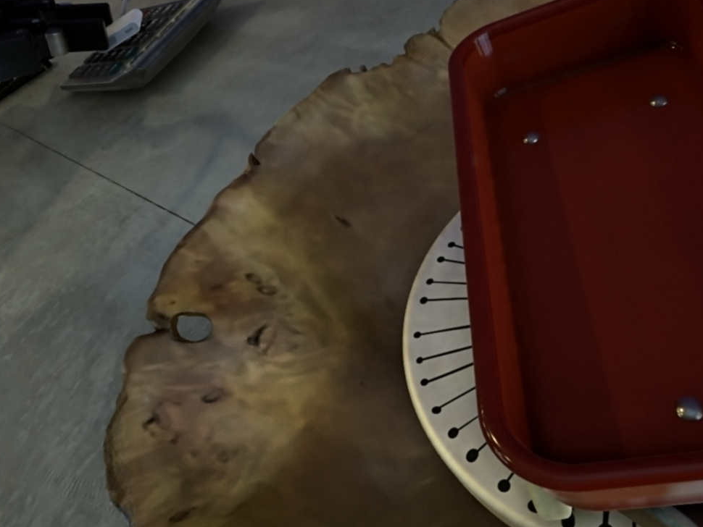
> Which has the lower depth value, the grey calculator at (95, 73) or the spot at (469, 328)?
A: the grey calculator at (95, 73)
B: the spot at (469, 328)
B
> am i right that the spot at (392, 384) is further from camera than the spot at (518, 16)
A: Yes
B: No
A
> What's the camera's distance to the spot at (356, 128)?
A: 215 millimetres
B: 118 millimetres
A
